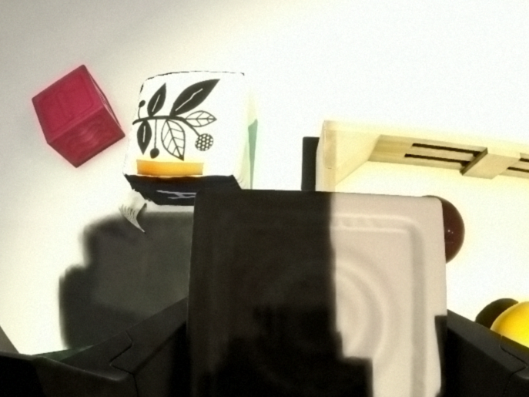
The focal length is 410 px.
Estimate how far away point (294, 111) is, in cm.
32.8
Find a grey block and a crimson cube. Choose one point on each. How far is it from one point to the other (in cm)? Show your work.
Grey block: pixel (319, 291), depth: about 8.0 cm
Crimson cube: pixel (72, 97), depth: about 27.3 cm
Difference across the image: about 21.4 cm
Depth difference = 27.3 - 8.0 = 19.3 cm
Total distance = sqrt(difference across the image^2 + depth difference^2) = sqrt(21.4^2 + 19.3^2) = 28.8 cm
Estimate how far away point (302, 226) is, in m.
0.082
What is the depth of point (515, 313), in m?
0.257
